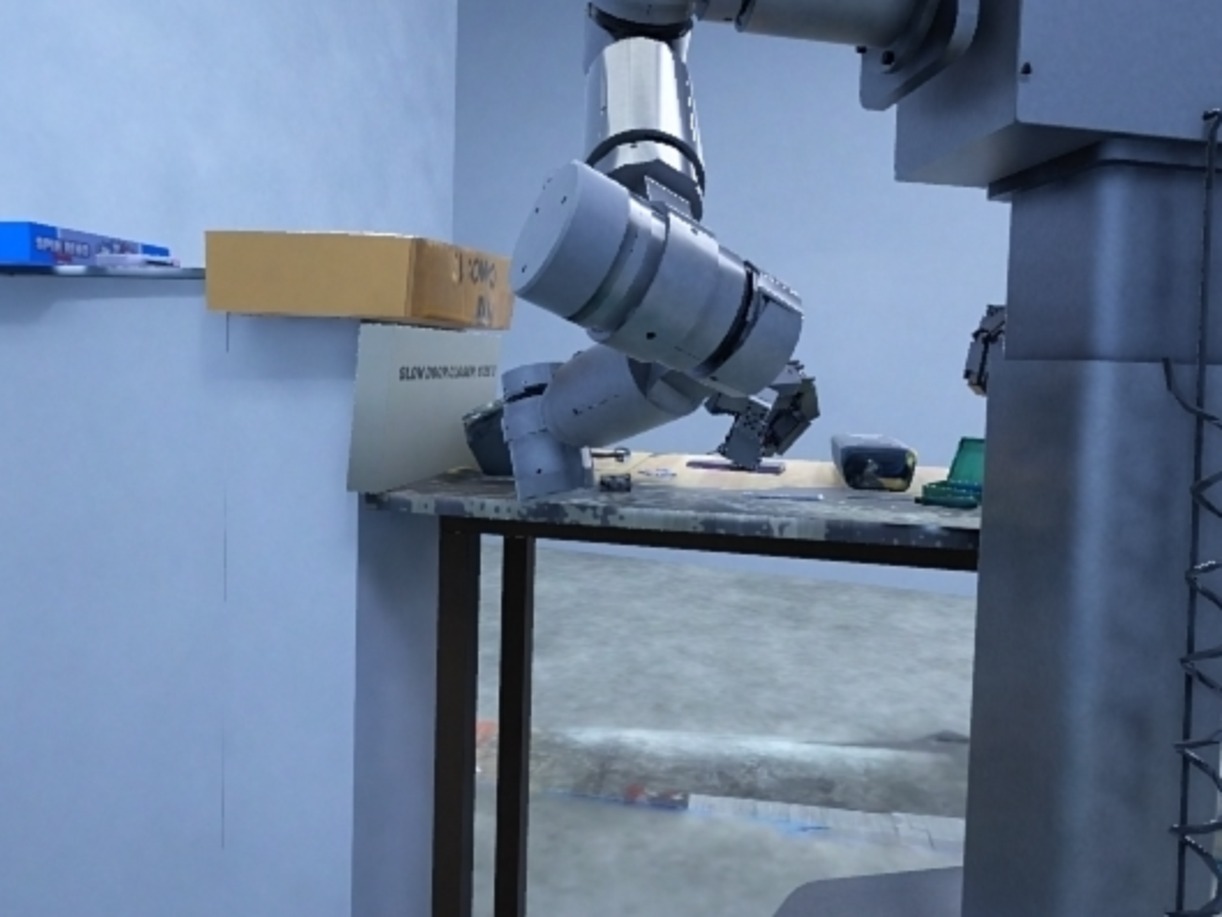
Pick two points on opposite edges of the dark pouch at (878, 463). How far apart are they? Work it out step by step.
True span ≈ 10.7 cm
Edges: (834, 463), (917, 463)
Span in pixels = 917 − 834 = 83 px
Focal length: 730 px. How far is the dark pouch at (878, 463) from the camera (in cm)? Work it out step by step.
Depth = focal length × true span / span in pixels = 730 × 10.7 / 83 = 94.1 cm
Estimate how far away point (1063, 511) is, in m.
0.563
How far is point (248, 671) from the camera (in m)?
0.905
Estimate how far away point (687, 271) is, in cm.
36.2
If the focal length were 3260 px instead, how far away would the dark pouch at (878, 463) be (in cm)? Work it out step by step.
Depth = focal length × true span / span in pixels = 3260 × 10.7 / 83 = 420.3 cm
